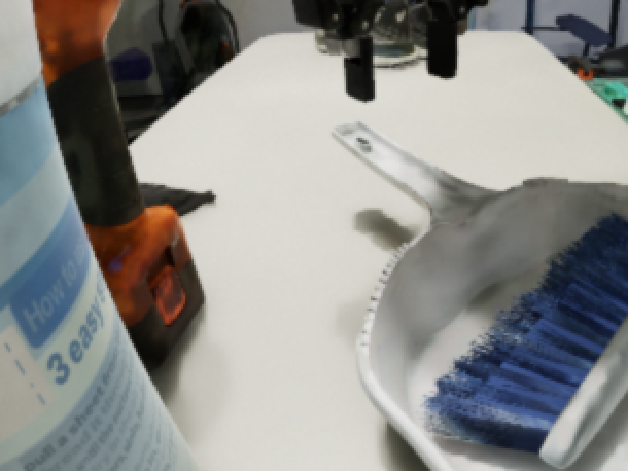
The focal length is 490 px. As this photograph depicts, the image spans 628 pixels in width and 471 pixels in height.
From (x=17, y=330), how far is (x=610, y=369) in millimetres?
208

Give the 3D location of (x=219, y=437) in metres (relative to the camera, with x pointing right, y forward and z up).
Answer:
(-0.051, 0.236, -0.101)

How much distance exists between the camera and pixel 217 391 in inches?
10.26

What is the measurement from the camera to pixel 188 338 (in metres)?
0.297

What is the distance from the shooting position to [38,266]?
11.3 centimetres

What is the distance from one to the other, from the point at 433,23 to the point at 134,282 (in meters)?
0.232

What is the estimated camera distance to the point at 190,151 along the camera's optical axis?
536 mm

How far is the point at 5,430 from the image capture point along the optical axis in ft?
0.353

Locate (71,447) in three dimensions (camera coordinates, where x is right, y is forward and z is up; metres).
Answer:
(-0.073, 0.126, -0.062)

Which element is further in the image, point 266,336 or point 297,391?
point 266,336

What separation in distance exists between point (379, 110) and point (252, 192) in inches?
9.06

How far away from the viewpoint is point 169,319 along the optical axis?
11.16 inches

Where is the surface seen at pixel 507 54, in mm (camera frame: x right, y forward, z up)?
(339, 788, 323)

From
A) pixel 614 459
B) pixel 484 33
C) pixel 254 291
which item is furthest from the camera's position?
pixel 484 33

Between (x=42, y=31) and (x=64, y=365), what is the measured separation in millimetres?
138

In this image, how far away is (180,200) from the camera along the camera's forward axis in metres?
0.432

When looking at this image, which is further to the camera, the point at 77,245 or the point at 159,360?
the point at 159,360

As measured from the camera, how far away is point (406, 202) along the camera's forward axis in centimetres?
40.1

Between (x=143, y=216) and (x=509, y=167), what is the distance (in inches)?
12.97

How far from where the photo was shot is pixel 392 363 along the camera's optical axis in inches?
9.04

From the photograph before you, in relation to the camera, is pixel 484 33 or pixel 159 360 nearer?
pixel 159 360

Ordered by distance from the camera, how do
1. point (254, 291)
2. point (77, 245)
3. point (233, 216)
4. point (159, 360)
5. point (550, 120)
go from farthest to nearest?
1. point (550, 120)
2. point (233, 216)
3. point (254, 291)
4. point (159, 360)
5. point (77, 245)

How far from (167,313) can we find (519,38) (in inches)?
36.39
